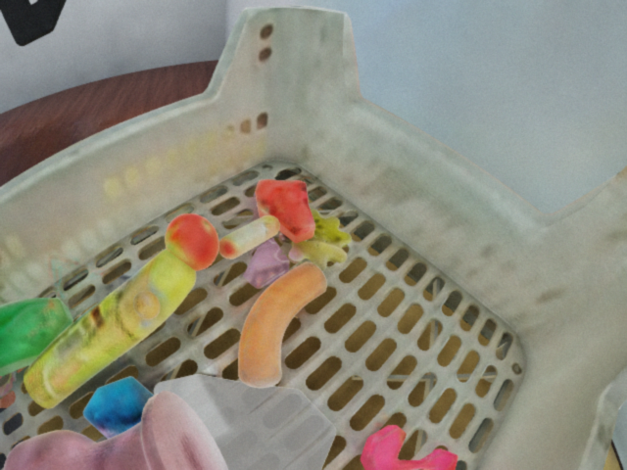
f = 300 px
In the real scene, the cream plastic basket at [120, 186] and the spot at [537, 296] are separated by 253 millimetres, point to point.
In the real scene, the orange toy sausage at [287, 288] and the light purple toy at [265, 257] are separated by 36 millimetres, point to point.
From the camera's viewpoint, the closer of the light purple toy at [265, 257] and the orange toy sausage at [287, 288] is the orange toy sausage.
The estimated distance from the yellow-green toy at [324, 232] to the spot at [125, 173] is 130 millimetres.
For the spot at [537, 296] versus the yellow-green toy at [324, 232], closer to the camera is the spot at [537, 296].
